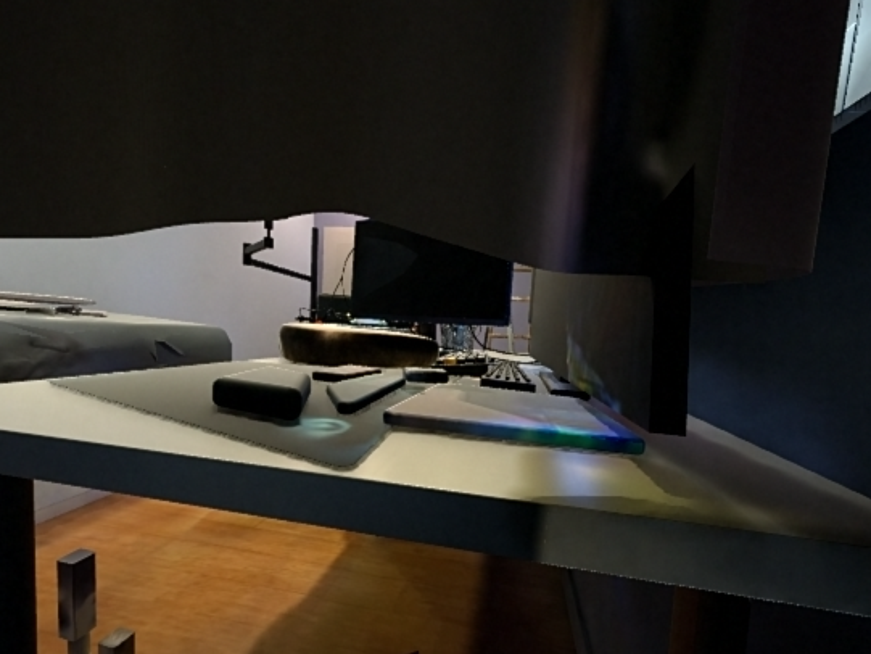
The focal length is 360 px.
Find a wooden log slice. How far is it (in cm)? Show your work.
Location: (319, 343)
Edges: (278, 341), (439, 353)
Size in pixels = √((439 − 278)² + (353 − 341)²) = 161 px
True size ≈ 33.8 cm
Depth = focal length × true size ÷ size in pixels = 360 × 33.8 ÷ 161 = 75.6 cm
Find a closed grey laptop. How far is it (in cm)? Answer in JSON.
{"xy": [511, 405], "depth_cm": 36.4}
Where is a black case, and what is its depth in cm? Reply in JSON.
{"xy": [243, 389], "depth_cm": 30.8}
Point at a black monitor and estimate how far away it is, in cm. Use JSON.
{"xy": [619, 332], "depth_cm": 27.7}
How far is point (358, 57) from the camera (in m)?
0.21
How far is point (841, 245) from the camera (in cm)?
27.2
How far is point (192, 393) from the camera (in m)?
0.38
